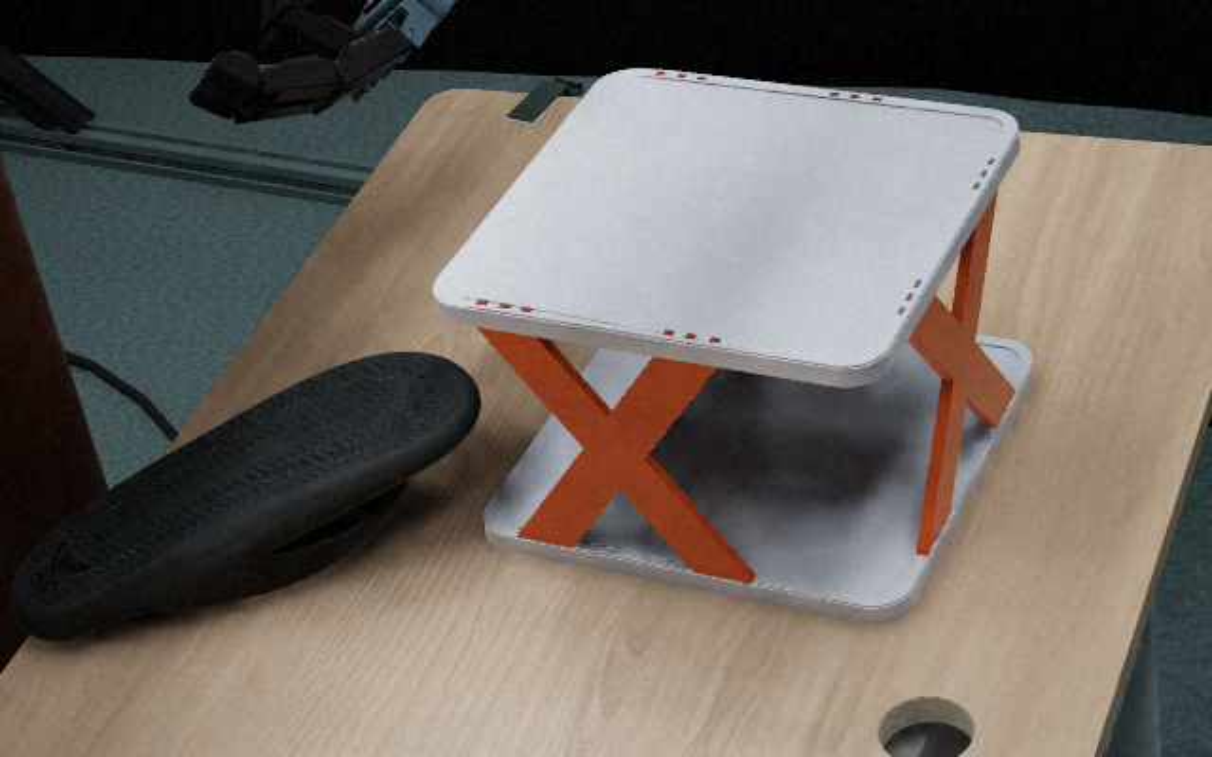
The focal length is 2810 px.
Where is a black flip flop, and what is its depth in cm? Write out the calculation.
Location: (222, 510)
Edge pixels: (26, 633), (475, 384)
Span in pixels = sqrt((475 - 26)^2 + (633 - 384)^2) = 513 px
True span: about 28.5 cm
Distance = focal length * true span / span in pixels = 2810 * 28.5 / 513 = 156.1 cm
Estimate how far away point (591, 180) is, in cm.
156.3
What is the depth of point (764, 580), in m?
1.517
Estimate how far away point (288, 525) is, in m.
1.556
